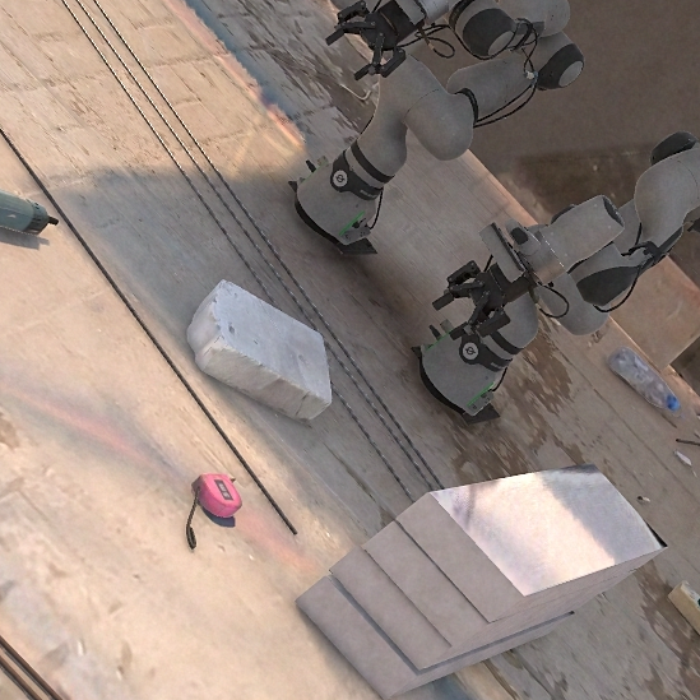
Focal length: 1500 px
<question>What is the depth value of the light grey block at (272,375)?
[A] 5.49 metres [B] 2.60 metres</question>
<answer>B</answer>
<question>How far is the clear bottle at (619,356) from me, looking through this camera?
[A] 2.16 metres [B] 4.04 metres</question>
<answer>B</answer>
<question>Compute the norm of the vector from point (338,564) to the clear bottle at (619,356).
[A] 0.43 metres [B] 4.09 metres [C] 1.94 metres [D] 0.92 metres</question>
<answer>C</answer>
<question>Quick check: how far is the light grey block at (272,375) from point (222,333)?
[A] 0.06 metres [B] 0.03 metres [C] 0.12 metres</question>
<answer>C</answer>
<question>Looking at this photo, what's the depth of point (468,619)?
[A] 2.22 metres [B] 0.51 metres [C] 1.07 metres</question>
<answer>A</answer>
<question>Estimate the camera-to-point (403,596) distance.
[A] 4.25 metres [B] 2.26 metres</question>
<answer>B</answer>
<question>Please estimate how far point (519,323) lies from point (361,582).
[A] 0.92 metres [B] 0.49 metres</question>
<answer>A</answer>
